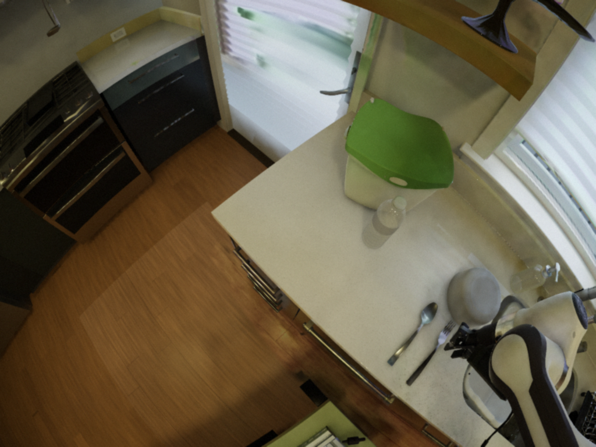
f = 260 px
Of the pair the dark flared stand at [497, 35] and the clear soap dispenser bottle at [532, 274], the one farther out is the clear soap dispenser bottle.
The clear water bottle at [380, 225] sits 21.8 in from the camera.
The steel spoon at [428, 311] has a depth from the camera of 23.5 in.
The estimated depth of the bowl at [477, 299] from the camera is 21.5 in.
